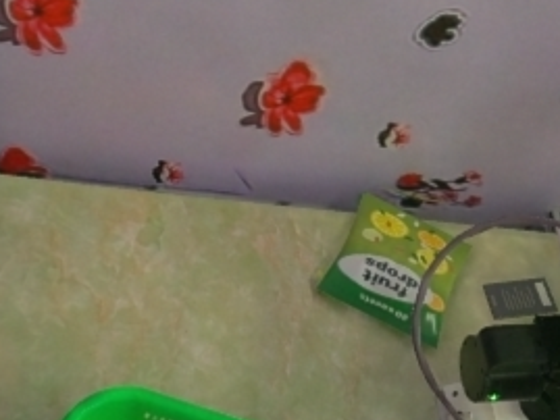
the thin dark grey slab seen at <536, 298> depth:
115.7 cm
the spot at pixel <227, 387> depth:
102.1 cm
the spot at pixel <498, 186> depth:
121.7 cm
